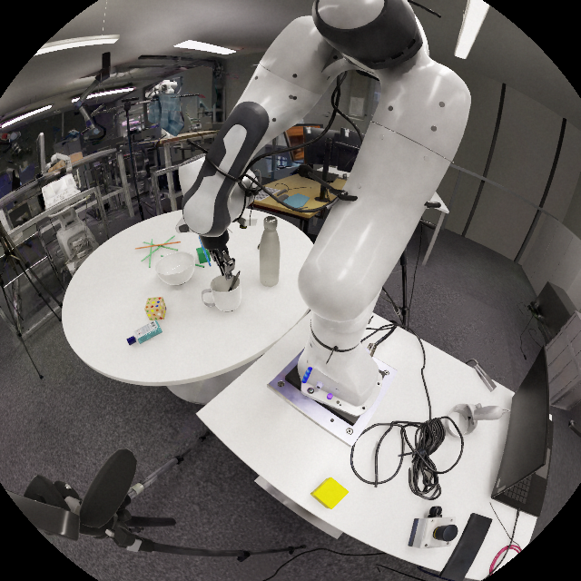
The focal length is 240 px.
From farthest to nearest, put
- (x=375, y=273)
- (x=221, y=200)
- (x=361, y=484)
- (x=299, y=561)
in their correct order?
(x=299, y=561)
(x=361, y=484)
(x=221, y=200)
(x=375, y=273)

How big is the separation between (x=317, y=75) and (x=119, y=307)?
88.3 cm

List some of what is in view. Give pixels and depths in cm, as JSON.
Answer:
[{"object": "mug", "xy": [221, 290], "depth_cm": 75.8}, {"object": "stop button box", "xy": [432, 521], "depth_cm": 25.5}, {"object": "laptop", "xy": [535, 384], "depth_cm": 35.8}, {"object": "teal sanitizer bottle", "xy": [142, 336], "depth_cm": 60.1}, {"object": "grey bottle", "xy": [270, 270], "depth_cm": 79.6}, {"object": "translucent bowl", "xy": [178, 274], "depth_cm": 75.3}]

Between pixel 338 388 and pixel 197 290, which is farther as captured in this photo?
pixel 197 290

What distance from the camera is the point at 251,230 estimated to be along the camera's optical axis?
3.874 feet

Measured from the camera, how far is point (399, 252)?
0.277 meters

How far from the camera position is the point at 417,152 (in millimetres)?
195

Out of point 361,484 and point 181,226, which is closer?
point 361,484

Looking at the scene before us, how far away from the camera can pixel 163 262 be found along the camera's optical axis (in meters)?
0.828

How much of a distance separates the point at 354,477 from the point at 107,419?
1.397m

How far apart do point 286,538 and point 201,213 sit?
129.0 cm

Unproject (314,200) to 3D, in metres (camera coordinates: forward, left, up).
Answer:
(1.601, -0.169, 0.635)

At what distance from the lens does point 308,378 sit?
52.0 cm

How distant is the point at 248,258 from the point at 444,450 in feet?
3.145

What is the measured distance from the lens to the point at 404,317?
104.8 cm

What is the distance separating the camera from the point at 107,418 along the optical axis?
3.240 ft

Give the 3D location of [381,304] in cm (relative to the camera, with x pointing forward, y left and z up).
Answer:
(191.2, -76.5, -11.8)

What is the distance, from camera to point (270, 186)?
1.805 m
